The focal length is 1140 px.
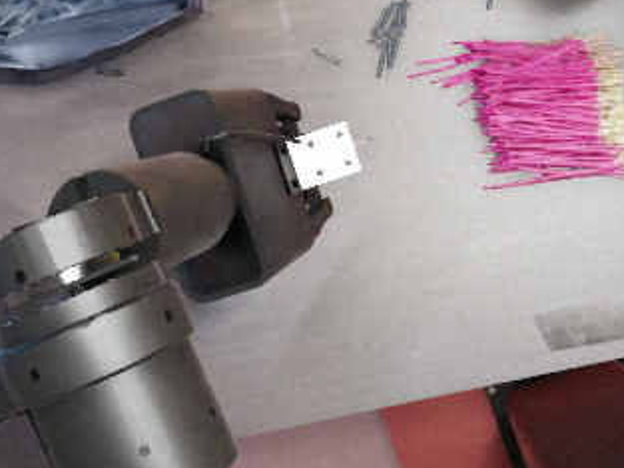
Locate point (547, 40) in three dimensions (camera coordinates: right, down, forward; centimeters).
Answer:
(15.5, -12.7, 74.5)

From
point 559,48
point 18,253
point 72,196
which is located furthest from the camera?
point 559,48

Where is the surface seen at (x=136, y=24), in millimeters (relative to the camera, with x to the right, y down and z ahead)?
(-116, -138, 754)

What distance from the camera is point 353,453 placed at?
1520mm

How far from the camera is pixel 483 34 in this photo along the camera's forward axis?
754 millimetres

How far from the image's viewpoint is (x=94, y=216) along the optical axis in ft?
1.234

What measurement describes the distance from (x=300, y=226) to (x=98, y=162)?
0.767 ft

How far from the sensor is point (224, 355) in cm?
77.2

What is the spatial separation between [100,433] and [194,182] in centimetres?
13.5

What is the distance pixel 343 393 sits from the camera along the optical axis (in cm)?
76.7

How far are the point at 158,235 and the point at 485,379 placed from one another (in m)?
0.387

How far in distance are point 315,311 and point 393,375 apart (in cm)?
6.8

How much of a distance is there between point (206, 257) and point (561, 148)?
0.301 metres

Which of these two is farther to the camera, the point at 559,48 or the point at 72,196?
the point at 559,48

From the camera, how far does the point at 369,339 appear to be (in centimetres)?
76.4

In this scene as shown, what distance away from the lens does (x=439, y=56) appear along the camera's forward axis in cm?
75.7

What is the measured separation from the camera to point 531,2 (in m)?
0.751

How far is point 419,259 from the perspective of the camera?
2.496ft

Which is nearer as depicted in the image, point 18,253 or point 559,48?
point 18,253

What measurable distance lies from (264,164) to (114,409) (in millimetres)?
221

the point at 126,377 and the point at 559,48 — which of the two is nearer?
the point at 126,377

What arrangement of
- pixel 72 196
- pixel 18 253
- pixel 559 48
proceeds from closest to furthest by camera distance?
pixel 18 253, pixel 72 196, pixel 559 48

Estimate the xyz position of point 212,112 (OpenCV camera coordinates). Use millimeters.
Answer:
(-46, -56, 523)
